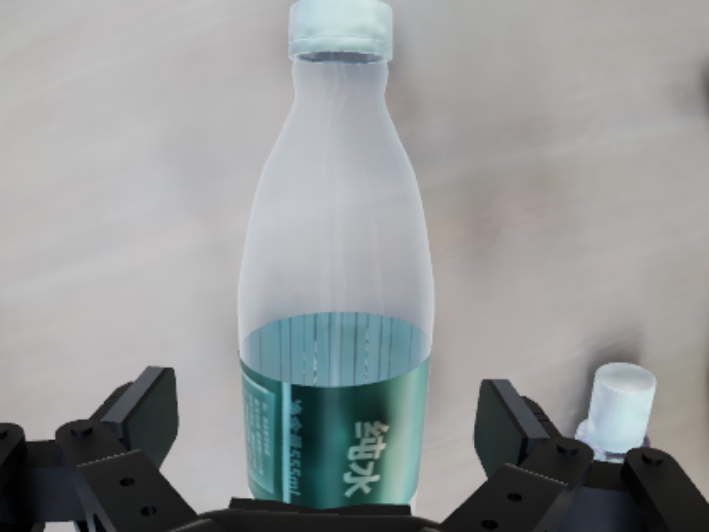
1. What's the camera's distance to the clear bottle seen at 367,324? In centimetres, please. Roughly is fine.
15
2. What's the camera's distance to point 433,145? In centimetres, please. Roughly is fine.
20
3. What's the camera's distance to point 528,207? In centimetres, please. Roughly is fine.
20
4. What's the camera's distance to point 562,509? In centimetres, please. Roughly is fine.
8
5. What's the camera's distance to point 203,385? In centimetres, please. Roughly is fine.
22
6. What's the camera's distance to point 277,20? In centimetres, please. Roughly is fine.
18
